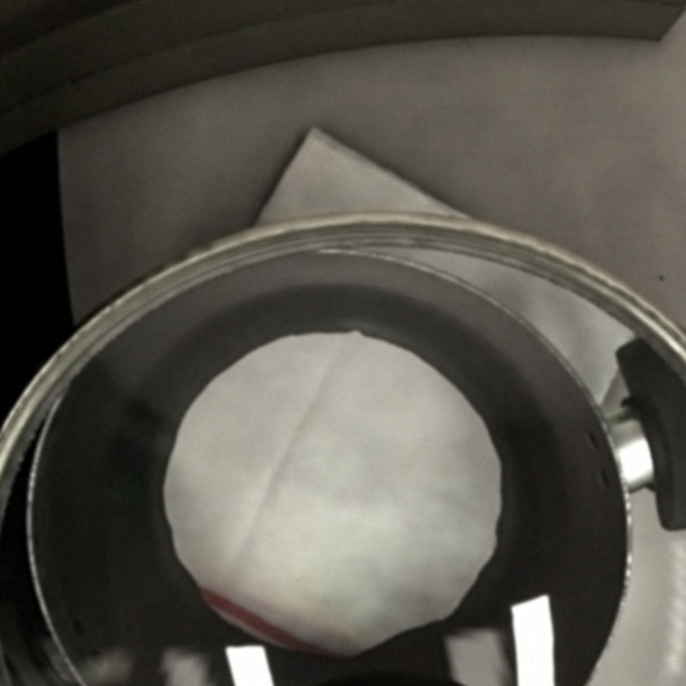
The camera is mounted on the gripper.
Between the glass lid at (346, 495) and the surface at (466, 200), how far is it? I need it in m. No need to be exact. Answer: 0.24 m
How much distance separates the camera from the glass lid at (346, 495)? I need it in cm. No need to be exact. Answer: 10 cm
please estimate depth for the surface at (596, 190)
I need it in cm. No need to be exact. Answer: 29 cm
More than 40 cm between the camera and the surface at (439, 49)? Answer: no
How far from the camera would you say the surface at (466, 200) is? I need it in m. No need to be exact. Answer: 0.30 m
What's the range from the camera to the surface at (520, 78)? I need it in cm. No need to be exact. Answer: 30 cm
